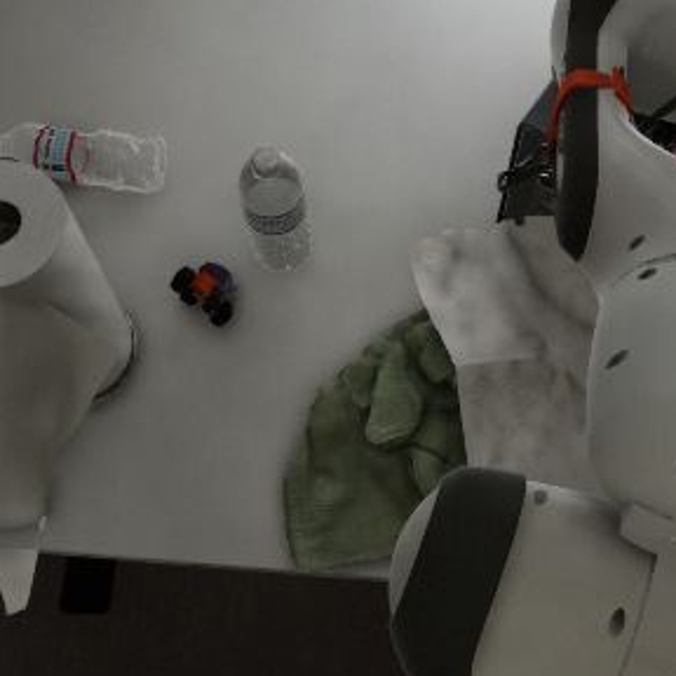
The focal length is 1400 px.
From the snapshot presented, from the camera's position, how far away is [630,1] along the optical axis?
32.75 inches

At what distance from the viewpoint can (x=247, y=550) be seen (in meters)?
1.362

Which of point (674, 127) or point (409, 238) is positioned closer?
point (674, 127)

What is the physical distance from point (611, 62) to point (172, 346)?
744 millimetres

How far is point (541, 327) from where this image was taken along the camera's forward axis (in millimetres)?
1361

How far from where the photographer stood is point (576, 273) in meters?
1.375

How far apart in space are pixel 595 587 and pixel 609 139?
253 mm

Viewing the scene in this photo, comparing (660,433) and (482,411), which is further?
(482,411)

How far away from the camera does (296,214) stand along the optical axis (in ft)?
4.455

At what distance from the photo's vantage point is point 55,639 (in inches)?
82.29

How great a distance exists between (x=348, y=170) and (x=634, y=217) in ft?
2.730

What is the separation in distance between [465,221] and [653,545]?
880mm

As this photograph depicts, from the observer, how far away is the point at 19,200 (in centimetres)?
119.1

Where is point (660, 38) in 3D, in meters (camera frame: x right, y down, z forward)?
(0.197, -0.183, 0.831)

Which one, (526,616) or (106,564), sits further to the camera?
(106,564)

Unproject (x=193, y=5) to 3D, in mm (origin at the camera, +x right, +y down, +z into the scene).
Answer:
(-165, -382, 1599)

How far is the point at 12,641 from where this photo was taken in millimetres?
2092
